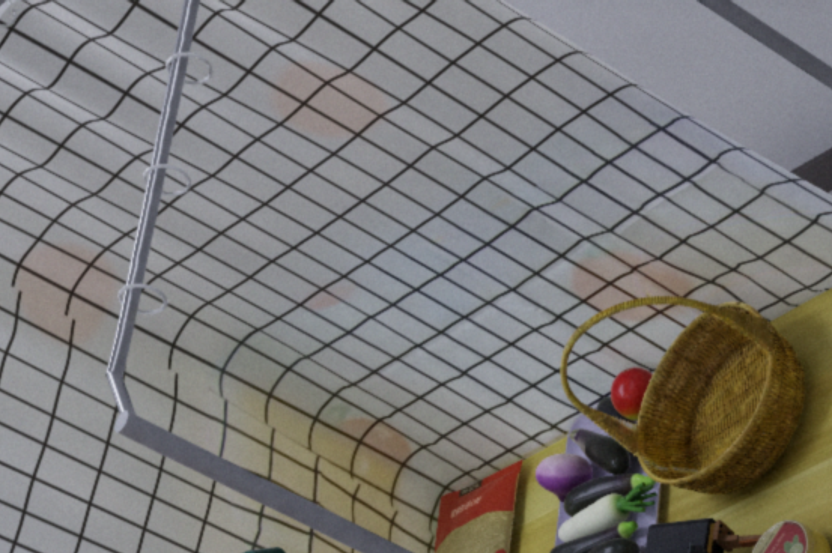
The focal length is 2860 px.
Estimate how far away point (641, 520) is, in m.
3.819
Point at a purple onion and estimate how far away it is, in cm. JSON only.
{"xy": [555, 477], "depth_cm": 391.5}
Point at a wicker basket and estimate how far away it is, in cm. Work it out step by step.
Position in the image: (695, 404)
Opposite edges: (610, 307), (775, 461)
Span in the image = √((775 - 610)² + (461 - 307)²) = 226 px
Real span ≈ 29.4 cm
Depth = focal length × real span / span in the image = 2860 × 29.4 / 226 = 372.1 cm
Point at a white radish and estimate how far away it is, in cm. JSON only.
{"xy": [611, 516], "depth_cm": 382.1}
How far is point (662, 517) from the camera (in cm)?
378.8
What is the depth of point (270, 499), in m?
2.641
